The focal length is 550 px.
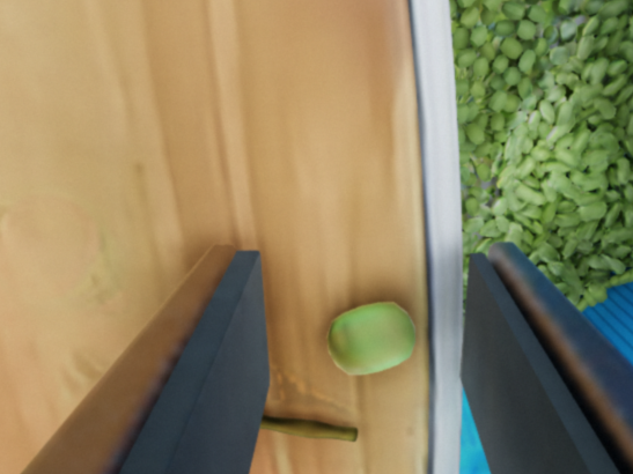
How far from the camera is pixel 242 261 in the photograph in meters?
0.07

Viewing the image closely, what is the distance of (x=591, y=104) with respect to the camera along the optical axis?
1.132 ft

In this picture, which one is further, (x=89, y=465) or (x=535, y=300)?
(x=535, y=300)

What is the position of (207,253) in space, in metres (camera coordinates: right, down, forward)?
(-0.014, 0.002, 0.072)

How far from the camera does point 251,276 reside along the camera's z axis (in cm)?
6.9

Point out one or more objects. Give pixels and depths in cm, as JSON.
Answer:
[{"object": "twig", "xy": [310, 429], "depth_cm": 9.0}, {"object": "pale green loose bean", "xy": [389, 339], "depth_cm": 8.0}]

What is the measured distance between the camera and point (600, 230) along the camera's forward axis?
36.5 centimetres

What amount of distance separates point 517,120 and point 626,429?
349 millimetres

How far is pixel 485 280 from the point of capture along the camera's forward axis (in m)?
0.07

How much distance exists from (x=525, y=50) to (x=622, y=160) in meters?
0.10

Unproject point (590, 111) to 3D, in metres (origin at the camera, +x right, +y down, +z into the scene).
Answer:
(0.179, -0.082, 0.346)

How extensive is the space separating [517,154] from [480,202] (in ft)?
0.13

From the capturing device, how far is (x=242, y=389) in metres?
0.06

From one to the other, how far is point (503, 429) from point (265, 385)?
1.37 inches

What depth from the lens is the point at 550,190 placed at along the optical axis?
0.36 m

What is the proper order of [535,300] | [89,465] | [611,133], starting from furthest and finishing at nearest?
1. [611,133]
2. [535,300]
3. [89,465]

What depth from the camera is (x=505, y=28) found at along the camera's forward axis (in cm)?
33.9

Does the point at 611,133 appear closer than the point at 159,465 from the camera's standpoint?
No
